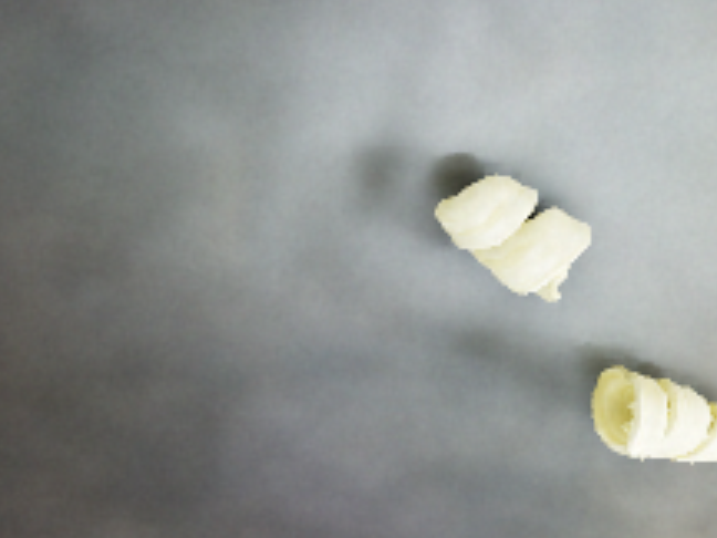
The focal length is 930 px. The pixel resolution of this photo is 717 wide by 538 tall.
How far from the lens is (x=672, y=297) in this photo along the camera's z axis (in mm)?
210

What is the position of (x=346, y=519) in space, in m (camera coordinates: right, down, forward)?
(-0.004, 0.060, 0.232)

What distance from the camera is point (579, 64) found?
181 millimetres

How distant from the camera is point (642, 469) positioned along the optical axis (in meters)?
0.23

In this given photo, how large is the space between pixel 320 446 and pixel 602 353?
6.6cm

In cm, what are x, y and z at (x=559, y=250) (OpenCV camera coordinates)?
(3.7, -0.4, 18.2)

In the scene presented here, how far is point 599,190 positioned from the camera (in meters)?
0.20

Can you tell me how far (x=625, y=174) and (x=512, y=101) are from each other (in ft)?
0.10

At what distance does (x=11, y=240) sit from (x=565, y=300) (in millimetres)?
118

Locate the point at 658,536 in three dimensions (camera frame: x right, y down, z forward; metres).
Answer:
(0.072, 0.064, 0.245)

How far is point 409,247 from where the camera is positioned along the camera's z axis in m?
0.20

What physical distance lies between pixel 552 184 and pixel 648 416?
0.171 ft

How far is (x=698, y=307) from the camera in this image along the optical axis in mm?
212

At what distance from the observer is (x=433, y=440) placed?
222 mm

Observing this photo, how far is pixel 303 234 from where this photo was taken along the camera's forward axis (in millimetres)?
192

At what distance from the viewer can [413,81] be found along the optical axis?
0.18 metres
